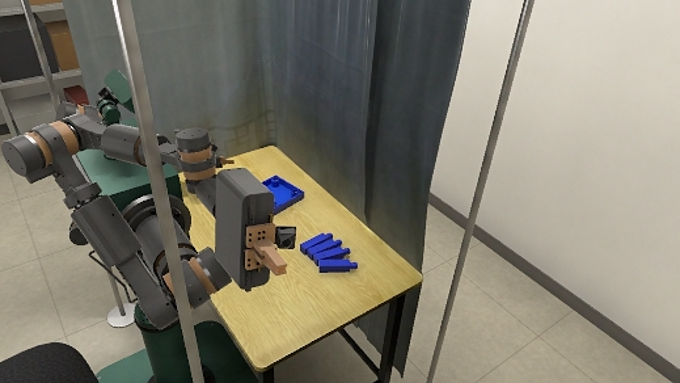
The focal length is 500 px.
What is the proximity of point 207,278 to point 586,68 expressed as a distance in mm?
1820

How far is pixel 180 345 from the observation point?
5.074ft

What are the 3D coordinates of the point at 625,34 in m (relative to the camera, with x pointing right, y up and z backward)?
(1.088, 0.596, -1.898)

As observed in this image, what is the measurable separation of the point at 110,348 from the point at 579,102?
229.6cm

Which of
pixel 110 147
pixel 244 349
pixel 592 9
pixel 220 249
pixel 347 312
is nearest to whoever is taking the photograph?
pixel 220 249

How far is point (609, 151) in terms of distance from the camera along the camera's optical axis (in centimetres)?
209.0

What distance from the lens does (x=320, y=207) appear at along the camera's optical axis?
185.5 centimetres

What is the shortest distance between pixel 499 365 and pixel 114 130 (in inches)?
76.52

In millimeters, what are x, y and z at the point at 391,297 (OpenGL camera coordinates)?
(155, -322, -1512)

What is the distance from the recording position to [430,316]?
94.73 inches

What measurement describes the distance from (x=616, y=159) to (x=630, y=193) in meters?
0.154

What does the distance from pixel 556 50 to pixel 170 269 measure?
1.930m

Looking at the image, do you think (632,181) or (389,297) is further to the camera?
(632,181)

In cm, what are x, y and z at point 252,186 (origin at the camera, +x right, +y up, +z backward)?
(-11.3, 0.6, -64.0)

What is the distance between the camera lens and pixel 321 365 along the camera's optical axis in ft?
7.080

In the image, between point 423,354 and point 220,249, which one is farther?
point 423,354

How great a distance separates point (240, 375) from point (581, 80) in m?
1.813

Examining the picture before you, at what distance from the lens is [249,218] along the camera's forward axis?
62.4cm

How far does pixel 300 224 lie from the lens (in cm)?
176.9

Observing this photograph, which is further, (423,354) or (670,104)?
(423,354)

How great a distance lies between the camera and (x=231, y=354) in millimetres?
1889

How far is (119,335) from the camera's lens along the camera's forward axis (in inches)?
88.03

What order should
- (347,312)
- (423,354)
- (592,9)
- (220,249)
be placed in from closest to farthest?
(220,249) < (347,312) < (592,9) < (423,354)
